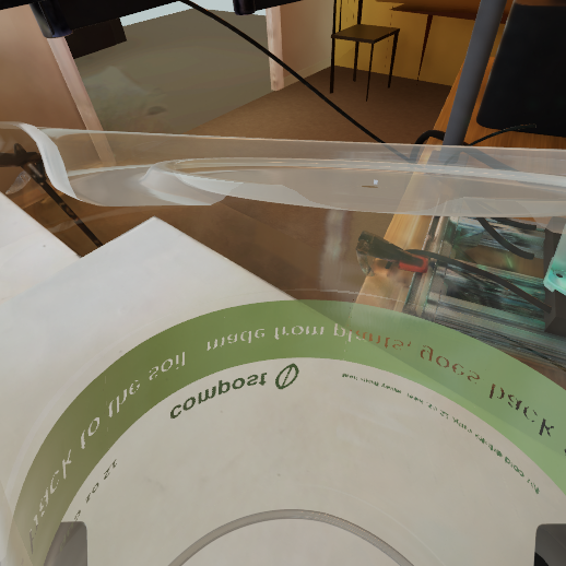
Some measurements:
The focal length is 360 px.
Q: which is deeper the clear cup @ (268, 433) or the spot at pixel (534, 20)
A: The spot at pixel (534, 20)
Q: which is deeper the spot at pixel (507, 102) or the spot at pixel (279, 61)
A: The spot at pixel (507, 102)
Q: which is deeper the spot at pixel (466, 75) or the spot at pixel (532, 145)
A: The spot at pixel (532, 145)
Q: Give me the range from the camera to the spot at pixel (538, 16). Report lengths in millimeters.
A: ~709 millimetres
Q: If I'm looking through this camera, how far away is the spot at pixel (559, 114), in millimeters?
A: ~788 millimetres
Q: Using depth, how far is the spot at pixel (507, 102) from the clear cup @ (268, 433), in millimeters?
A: ~974 millimetres
